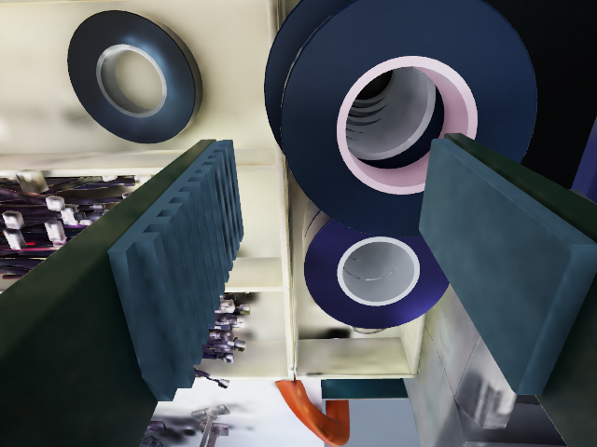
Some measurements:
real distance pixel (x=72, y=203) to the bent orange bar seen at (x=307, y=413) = 28.9 centimeters
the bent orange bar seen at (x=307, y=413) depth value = 35.2 centimeters
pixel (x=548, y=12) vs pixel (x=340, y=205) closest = pixel (x=340, y=205)
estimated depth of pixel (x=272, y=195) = 27.2 centimeters
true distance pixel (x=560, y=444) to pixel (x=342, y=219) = 21.9 centimeters
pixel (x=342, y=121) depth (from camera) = 10.9 centimeters
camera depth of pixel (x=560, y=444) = 21.3 centimeters
